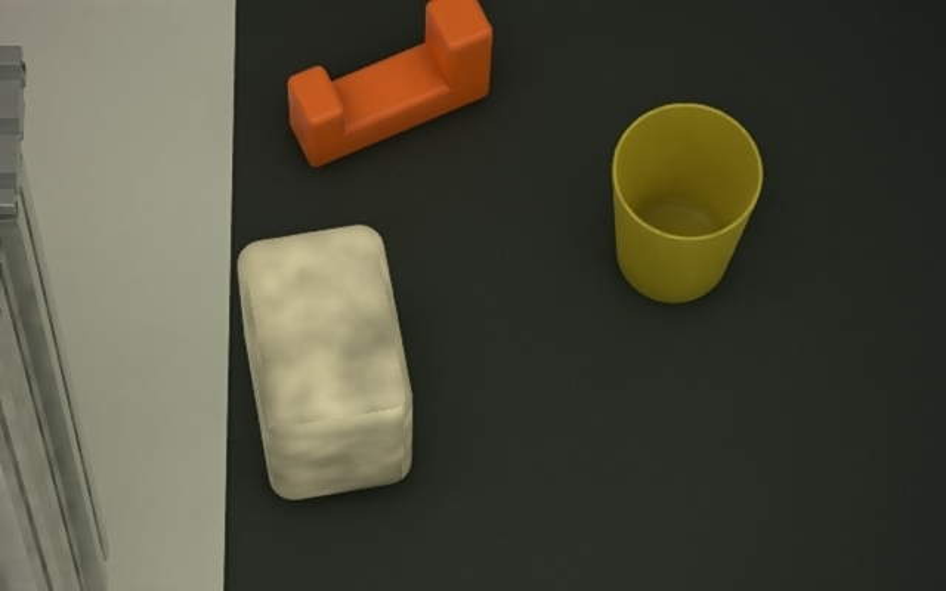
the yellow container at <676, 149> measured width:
0.07 meters.
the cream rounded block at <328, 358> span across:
0.07 meters.
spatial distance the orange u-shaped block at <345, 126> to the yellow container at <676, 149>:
0.17 meters.
